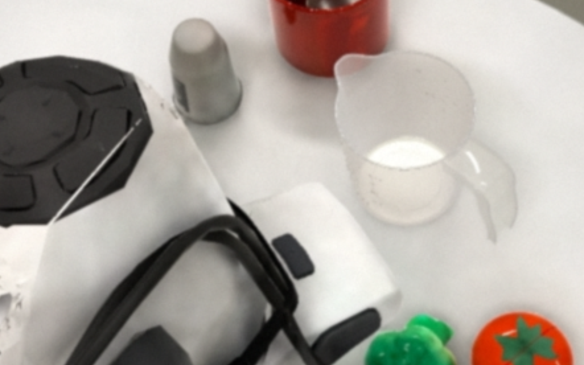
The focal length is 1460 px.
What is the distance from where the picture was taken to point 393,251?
2.955ft

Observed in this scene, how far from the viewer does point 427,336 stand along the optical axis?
2.676ft

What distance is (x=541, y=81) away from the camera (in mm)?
953

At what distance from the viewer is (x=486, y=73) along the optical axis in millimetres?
959

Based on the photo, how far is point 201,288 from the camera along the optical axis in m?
0.461

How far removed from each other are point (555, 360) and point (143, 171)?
1.475 feet

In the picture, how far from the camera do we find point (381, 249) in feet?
2.960

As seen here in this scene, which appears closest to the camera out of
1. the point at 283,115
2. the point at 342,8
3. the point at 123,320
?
the point at 123,320

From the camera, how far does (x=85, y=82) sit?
0.433 metres

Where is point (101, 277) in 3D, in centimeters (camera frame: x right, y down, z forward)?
(-5.5, 2.7, 41.7)

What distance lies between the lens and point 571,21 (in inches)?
38.35

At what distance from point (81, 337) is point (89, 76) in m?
0.080

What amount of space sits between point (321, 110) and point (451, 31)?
105 millimetres

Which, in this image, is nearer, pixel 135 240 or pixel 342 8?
pixel 135 240

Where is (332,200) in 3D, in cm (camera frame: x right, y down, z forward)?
(1.6, 0.7, 57.3)

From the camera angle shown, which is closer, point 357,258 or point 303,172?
point 357,258

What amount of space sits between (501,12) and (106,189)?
2.018ft
